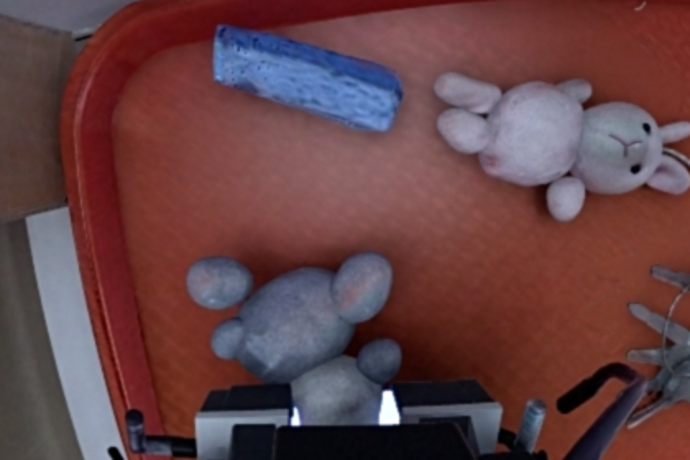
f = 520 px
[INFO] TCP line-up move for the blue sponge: Left: 0.4 cm, up: 10.6 cm
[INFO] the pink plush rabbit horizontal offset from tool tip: Right: 8.6 cm
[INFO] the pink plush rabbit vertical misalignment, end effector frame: Up: 8.9 cm
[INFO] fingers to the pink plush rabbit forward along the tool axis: 1.2 cm
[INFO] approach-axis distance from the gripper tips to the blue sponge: 1.5 cm
